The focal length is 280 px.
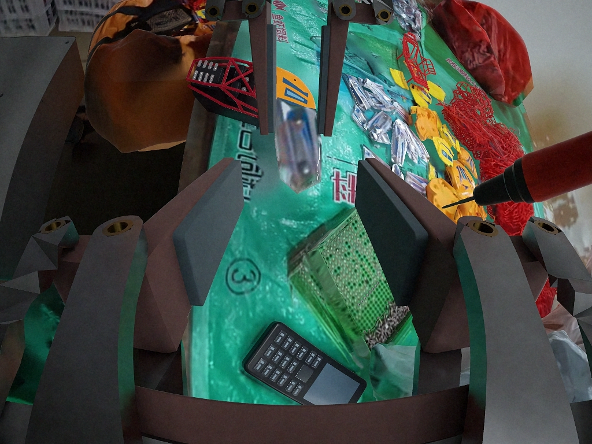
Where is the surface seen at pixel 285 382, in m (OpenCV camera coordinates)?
(-0.009, 0.138, 0.215)

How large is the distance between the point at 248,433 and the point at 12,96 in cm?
73.5

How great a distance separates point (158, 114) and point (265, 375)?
580mm

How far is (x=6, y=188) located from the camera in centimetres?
31.7

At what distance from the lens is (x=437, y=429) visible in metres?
0.018

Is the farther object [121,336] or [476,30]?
[476,30]

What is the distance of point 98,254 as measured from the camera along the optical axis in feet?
0.112

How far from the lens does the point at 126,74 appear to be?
1.408 feet

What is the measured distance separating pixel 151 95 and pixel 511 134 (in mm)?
760

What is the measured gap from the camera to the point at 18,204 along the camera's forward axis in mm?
364

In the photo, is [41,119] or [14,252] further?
[41,119]

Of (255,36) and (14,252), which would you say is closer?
(255,36)

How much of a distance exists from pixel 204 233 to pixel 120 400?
49mm

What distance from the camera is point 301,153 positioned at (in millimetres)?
155

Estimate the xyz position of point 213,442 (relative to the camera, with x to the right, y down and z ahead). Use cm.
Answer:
(-0.7, 1.9, 1.8)

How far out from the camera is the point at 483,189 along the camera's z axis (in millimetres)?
209

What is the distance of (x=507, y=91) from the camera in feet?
1.967
